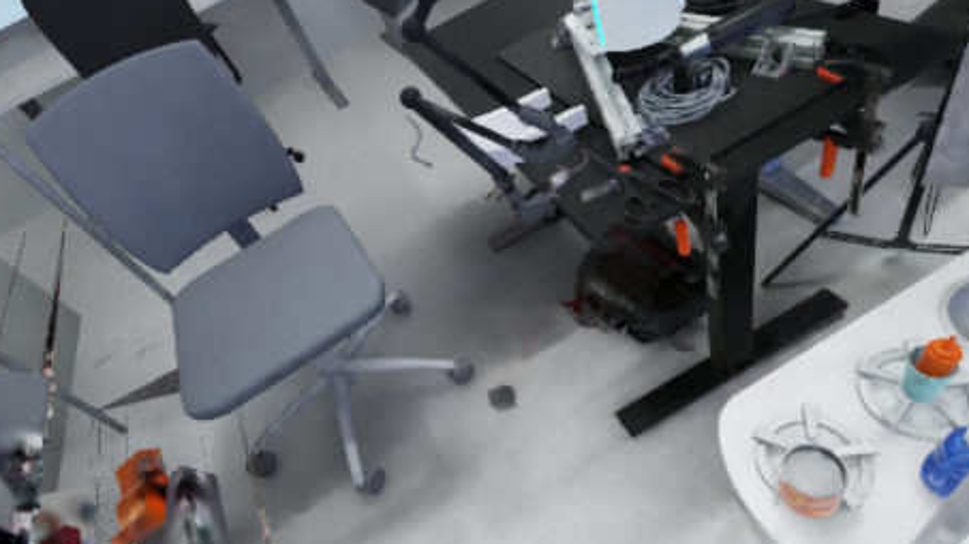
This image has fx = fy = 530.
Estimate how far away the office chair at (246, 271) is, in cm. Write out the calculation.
Real span ≈ 47.9 cm
Edge pixels: (173, 333), (327, 205)
Apparent span = √((327 - 173)² + (333 - 205)²) = 200 px
Distance = focal length · real span / apparent span = 530 · 47.9 / 200 = 126.9 cm
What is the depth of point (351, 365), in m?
1.448
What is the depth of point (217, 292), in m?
1.301
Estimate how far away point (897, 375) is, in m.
0.703
